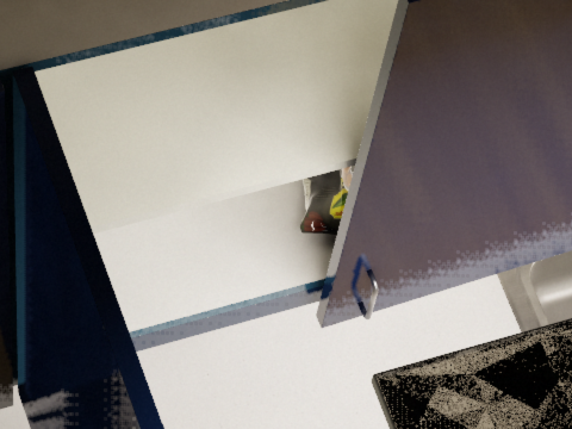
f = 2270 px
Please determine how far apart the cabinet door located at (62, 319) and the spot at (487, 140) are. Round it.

about 0.6 m

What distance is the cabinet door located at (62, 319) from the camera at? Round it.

about 2.5 m

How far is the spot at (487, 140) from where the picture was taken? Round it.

about 2.8 m

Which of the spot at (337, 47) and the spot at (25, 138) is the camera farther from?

the spot at (337, 47)

